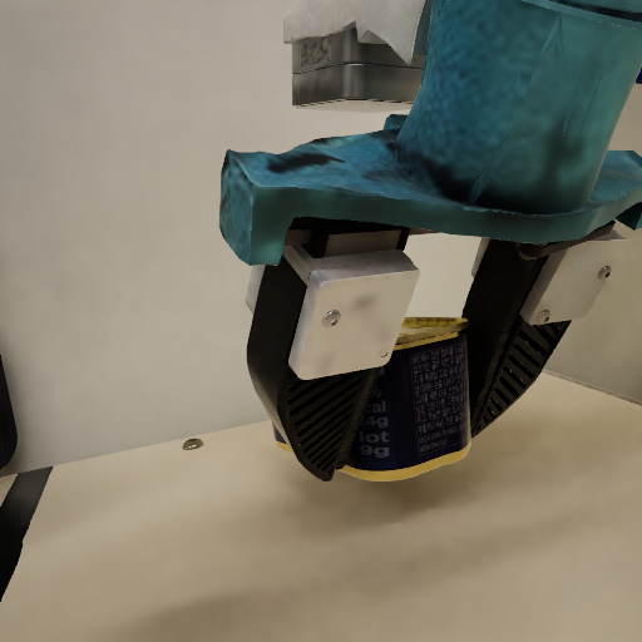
is pixel (378, 103) behind pixel (610, 455) depth-wise
No.
Depth of pixel (265, 533) from the viewer, in mm? Spell it out.
Two hundred seventy-two millimetres.
In this picture, how far from the camera is pixel (189, 602), in mm? Spell it out.
Two hundred twenty-nine millimetres.
